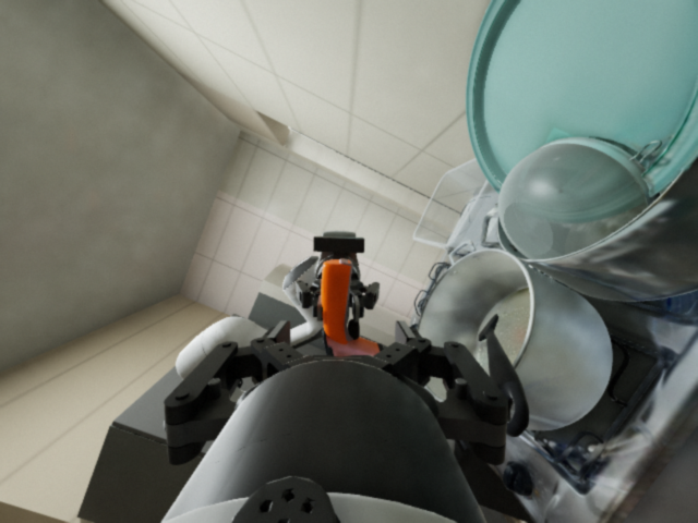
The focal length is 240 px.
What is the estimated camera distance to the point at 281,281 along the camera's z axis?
176.6 cm

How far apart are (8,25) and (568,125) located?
5.156 ft

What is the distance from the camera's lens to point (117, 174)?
132.8 cm

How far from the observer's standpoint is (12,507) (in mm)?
850

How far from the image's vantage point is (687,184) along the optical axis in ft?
0.764

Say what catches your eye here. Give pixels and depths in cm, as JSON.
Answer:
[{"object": "black spatula", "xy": [508, 384], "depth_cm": 22.6}, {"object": "orange infrared thermometer", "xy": [340, 280], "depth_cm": 27.7}]

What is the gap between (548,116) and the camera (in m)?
0.348

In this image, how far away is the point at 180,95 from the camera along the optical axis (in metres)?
1.491

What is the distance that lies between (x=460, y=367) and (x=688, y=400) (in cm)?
39.3

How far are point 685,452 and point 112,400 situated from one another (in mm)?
2029

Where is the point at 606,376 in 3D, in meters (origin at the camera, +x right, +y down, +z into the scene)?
(0.341, 0.152, 0.318)

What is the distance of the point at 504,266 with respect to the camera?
46.7cm

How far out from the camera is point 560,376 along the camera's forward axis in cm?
30.7

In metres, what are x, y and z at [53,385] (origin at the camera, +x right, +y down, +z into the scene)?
(-1.528, 0.641, 1.246)

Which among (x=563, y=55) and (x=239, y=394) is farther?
(x=239, y=394)

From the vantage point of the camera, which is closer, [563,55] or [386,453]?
[386,453]

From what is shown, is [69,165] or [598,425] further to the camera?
[69,165]

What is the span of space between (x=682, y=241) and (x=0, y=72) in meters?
1.714
